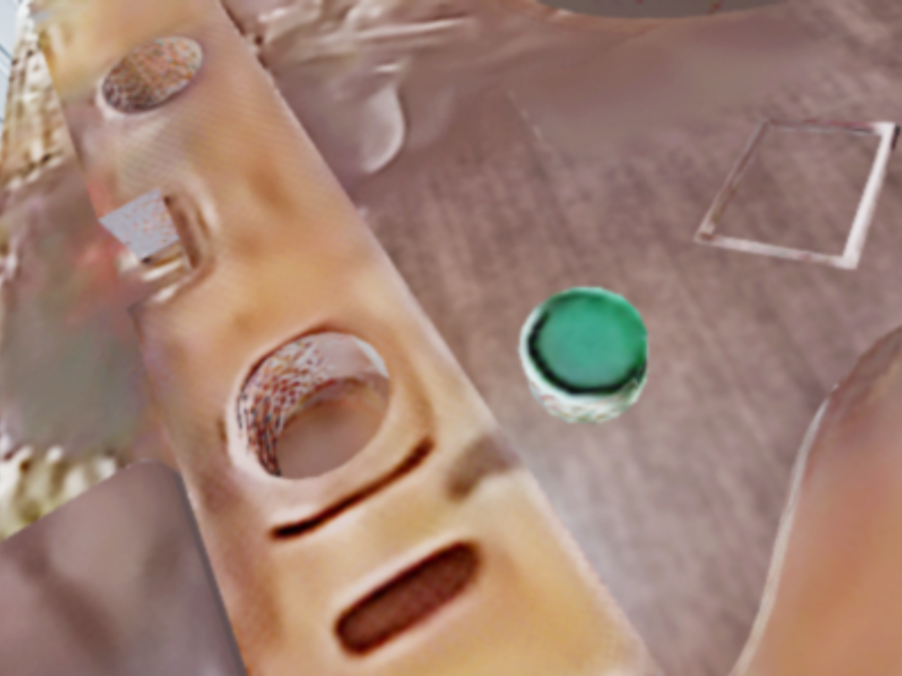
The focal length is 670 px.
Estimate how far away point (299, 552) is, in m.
0.12
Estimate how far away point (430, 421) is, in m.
0.13
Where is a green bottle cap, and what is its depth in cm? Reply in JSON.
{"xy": [573, 347], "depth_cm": 14.5}
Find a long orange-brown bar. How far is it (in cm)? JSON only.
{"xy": [498, 634], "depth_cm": 11.1}
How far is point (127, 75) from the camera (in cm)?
22.3
